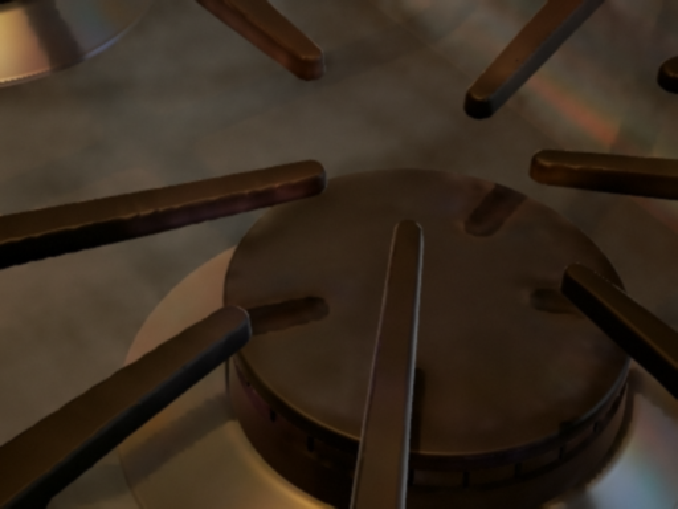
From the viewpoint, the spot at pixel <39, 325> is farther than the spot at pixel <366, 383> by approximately 62 mm.
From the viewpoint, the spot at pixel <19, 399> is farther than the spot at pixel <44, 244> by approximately 69 mm.
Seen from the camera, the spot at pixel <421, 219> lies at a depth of 403 mm.
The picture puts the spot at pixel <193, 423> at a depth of 388 mm.
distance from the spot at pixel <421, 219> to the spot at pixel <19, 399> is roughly 104 mm
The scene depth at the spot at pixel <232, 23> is 401 mm.
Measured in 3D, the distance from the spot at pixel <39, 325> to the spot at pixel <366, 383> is 101 mm.
